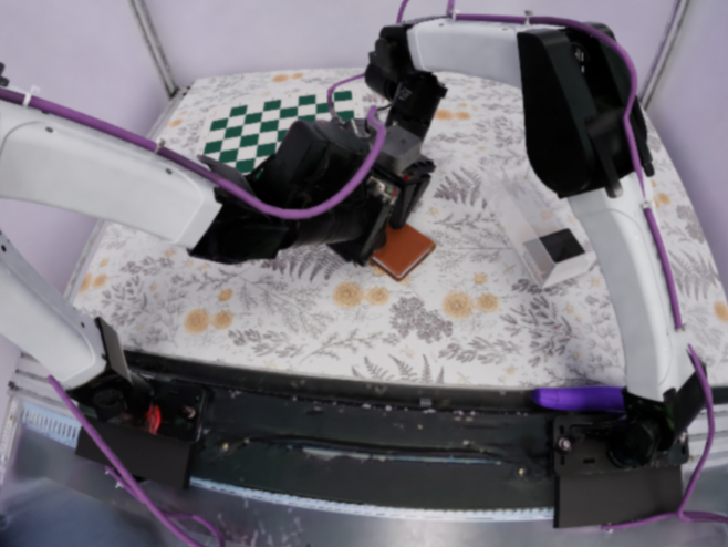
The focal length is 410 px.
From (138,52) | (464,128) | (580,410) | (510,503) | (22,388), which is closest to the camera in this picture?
(510,503)

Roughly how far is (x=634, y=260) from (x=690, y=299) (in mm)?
394

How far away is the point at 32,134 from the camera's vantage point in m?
0.165

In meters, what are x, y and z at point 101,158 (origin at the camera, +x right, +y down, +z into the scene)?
(-0.160, -0.071, 0.207)

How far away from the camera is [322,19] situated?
0.771 m

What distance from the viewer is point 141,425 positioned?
1.422 feet

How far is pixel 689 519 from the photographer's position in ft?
0.982

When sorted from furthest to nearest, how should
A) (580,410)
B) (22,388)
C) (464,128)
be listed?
(464,128) → (22,388) → (580,410)

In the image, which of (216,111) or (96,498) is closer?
(96,498)

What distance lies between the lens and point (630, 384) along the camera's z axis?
1.025 feet

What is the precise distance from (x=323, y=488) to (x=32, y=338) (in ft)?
1.099

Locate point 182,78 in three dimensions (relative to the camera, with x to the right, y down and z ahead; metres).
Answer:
(-0.473, -0.513, 0.913)

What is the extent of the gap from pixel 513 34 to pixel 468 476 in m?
0.438

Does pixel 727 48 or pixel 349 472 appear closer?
pixel 349 472

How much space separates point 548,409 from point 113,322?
63.1 cm

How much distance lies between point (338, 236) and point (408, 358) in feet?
0.606

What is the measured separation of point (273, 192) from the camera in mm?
340

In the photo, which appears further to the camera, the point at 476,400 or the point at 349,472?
the point at 476,400

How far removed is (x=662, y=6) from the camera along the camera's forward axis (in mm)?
581

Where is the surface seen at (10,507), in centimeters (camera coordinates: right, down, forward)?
(-53.9, 35.0, 38.1)

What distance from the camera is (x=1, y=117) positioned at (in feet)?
0.479

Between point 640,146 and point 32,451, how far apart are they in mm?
823

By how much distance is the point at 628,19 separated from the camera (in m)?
0.636
